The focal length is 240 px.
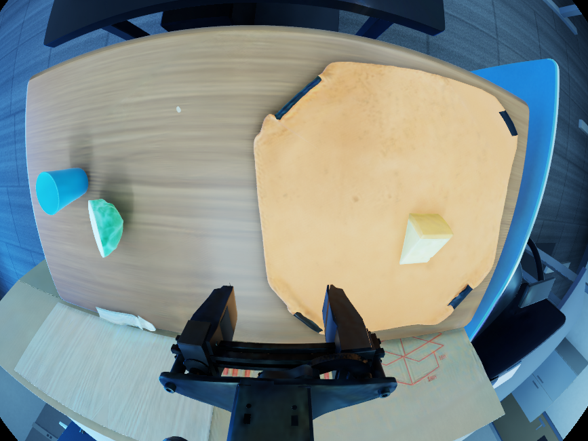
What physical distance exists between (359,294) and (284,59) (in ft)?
0.799

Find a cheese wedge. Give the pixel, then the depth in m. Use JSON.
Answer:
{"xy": [423, 241], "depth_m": 0.205}

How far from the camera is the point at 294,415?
0.064 metres

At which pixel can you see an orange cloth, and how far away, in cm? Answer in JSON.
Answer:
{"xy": [409, 121], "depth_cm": 19.2}

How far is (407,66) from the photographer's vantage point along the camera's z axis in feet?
0.576

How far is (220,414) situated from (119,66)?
367 millimetres

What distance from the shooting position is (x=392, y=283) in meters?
0.253

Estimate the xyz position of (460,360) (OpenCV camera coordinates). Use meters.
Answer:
(0.241, 0.203, 0.254)

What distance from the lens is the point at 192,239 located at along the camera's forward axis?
22.6 cm

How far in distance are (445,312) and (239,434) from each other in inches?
12.50

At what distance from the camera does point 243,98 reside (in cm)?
18.3

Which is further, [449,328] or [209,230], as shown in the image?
[449,328]

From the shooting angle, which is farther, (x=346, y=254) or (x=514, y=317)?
(x=514, y=317)

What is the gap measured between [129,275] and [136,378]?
0.420 ft

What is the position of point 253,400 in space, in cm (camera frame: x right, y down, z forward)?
(-1.4, 6.4, 6.9)

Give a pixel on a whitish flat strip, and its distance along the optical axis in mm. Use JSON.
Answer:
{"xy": [133, 321], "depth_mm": 262}

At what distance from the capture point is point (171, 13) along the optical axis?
1.148ft

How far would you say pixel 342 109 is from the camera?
0.187 meters

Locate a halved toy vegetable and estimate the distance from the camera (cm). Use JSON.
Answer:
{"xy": [106, 214], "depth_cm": 17.4}

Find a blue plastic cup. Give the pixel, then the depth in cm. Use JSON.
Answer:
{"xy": [51, 187], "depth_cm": 16.3}

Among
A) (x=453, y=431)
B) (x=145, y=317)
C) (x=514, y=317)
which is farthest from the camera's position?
(x=514, y=317)

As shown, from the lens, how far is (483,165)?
20.8 centimetres
